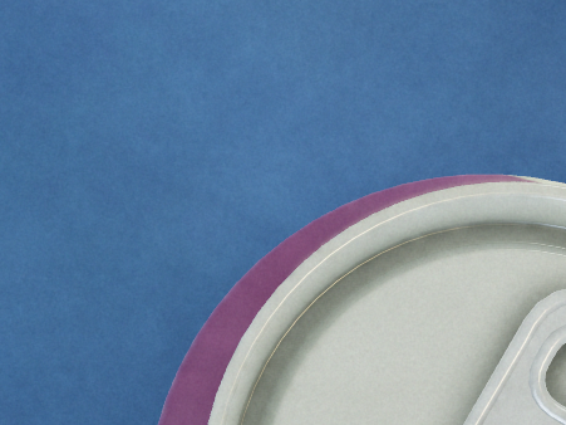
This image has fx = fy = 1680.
Relative to the camera, is the spot at pixel x=39, y=419 farther off than the spot at pixel x=454, y=328? Yep.
Which one is less deep in the scene, the spot at pixel x=511, y=321 or the spot at pixel x=305, y=208? The spot at pixel x=511, y=321 is in front.
Let me know whether the spot at pixel x=63, y=99 is farther from the camera than 0.2 meters. Yep.
Work out how far the spot at pixel x=411, y=71 is from the camera's viewpoint. Roughly 0.267 meters from the viewpoint.
What's the camera depth reading for the spot at pixel x=382, y=131? About 0.265 meters.
